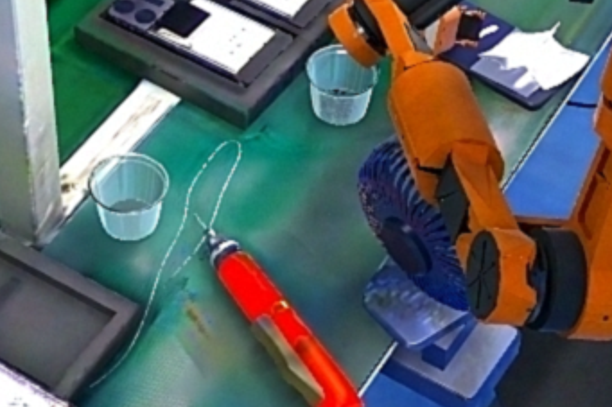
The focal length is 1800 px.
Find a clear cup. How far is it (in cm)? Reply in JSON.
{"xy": [325, 69], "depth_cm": 161.8}
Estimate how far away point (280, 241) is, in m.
1.501
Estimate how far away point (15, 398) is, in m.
1.348
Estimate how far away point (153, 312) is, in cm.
144.6
